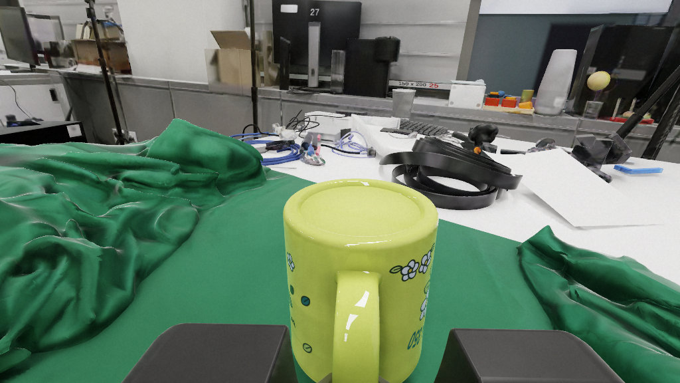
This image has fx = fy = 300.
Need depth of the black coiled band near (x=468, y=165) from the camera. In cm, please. Around 52.2 cm
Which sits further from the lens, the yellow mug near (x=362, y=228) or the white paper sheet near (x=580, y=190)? The white paper sheet
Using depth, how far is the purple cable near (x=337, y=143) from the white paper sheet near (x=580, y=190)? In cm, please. Around 58.0 cm
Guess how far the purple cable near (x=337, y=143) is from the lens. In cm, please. Around 88.8 cm
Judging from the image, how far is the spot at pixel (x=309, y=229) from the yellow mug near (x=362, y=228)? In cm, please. Around 2.6 cm
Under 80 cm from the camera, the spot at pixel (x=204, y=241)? Yes
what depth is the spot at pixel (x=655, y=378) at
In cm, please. Around 19.1 cm
